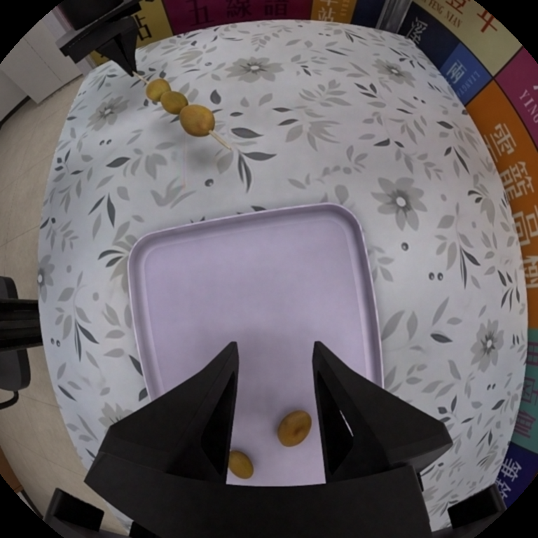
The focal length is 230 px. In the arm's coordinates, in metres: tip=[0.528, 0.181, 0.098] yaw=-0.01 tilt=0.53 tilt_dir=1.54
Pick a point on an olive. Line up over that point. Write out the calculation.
Olive: pixel (287, 431)
Going straight down, the gripper lands at: (273, 327)
Error right in the image ~ 0.012 m
Error up in the image ~ -0.089 m
Image right, in the arm's axes = (cos(yaw), sin(yaw)) = (cos(-0.01), sin(-0.01)) = (1.000, -0.010)
Image up, in the arm's axes = (-sin(yaw), cos(yaw)) = (0.010, 1.000)
Move = error right * image right + error up * image up = 0.012 * (1.000, -0.010) + (-0.089) * (0.010, 1.000) = (0.011, -0.089) m
New position = tip + move = (0.528, 0.181) + (0.011, -0.089) = (0.539, 0.092) m
Length of the move = sqrt(0.011**2 + (-0.089)**2) = 0.090 m
Lined up already (within 0.02 m)? 0.090 >= 0.02, so no
